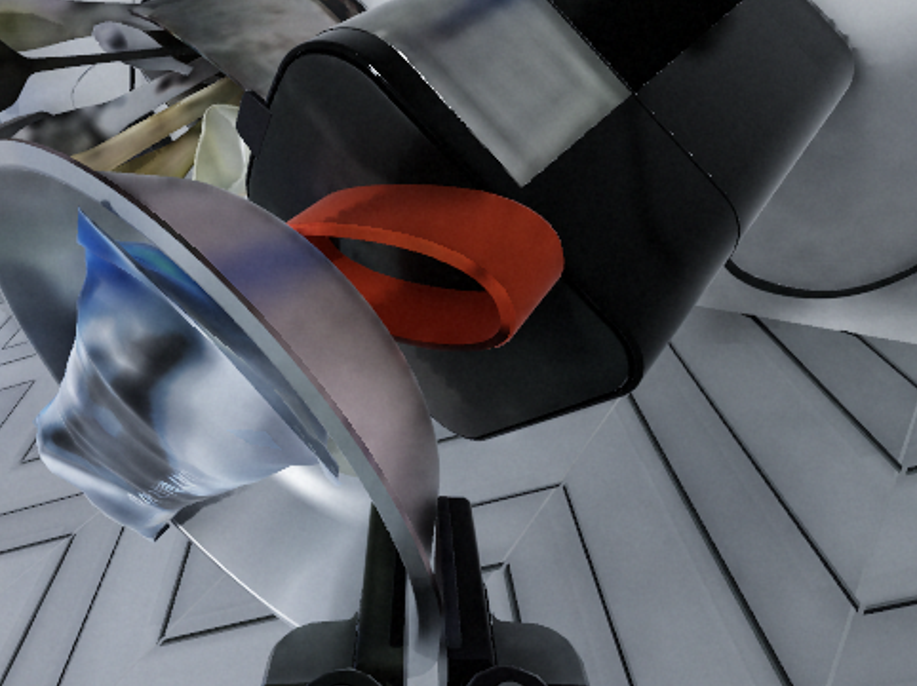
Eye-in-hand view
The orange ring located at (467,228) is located 9 centimeters from the end effector's fingertips.
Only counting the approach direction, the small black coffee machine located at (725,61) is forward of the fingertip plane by 18 centimeters.
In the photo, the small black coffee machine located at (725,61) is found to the right of the gripper.
